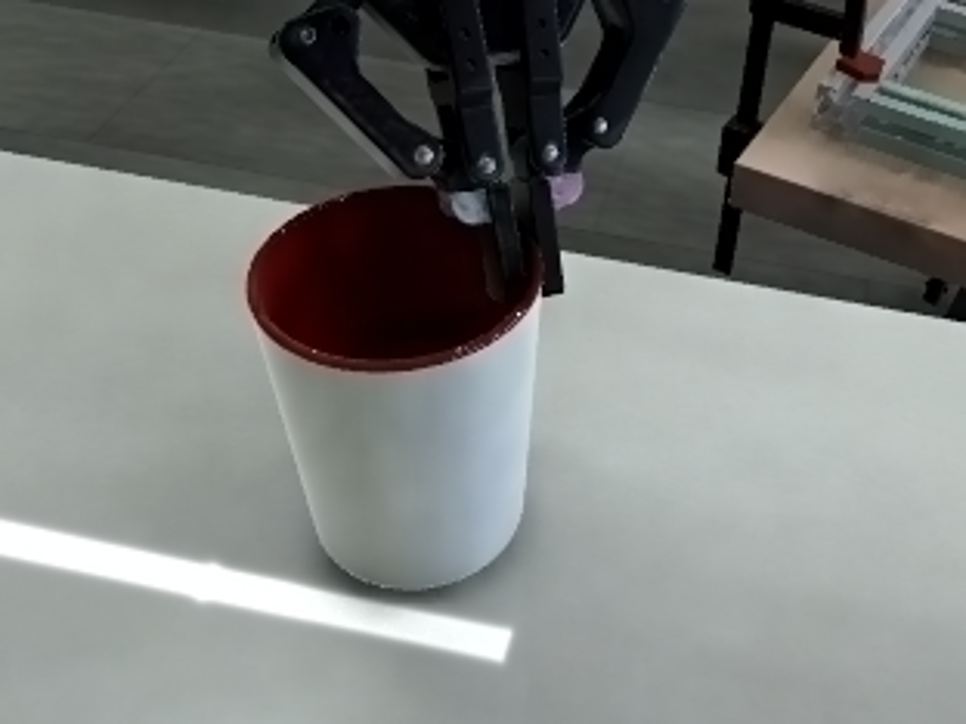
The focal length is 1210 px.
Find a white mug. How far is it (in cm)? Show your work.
Location: (357, 270)
Endpoints: (393, 185), (393, 587)
Apparent size = 587 - 185 = 402 px
Physical size: about 13.3 cm
Depth = focal length * physical size / apparent size = 1210 * 13.3 / 402 = 40.0 cm
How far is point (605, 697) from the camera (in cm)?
38.4
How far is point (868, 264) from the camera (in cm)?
200.1
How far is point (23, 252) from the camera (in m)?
0.536
